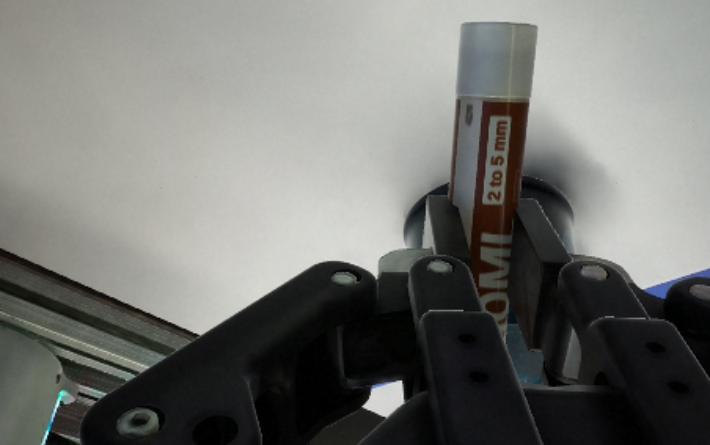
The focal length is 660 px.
(1) From this vantage point, how far off is the brown-and-white marker at (490, 175)?
Solution: 15.5 centimetres
(2) From this vantage point, how far off is the surface at (685, 264)?
Solution: 44.8 centimetres
(3) From this vantage point, how far off is the surface at (431, 387)?
Solution: 9.2 centimetres
(4) From this vantage point, how far off is the surface at (684, 208)?
Solution: 39.8 centimetres
(5) From this vantage point, how far off is the surface at (398, 330)?
Solution: 12.3 centimetres
